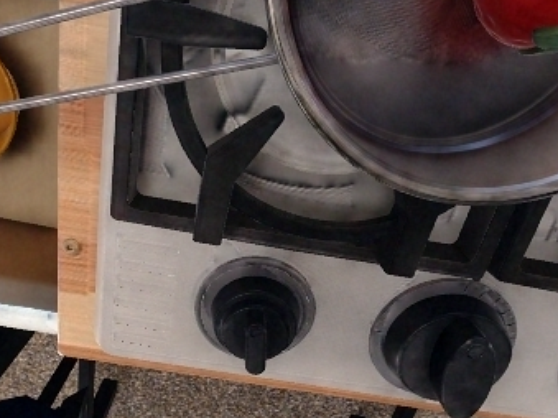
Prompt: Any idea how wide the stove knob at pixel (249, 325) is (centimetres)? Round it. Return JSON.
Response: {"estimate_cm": 3}

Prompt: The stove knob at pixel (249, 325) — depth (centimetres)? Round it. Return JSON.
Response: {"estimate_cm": 13}

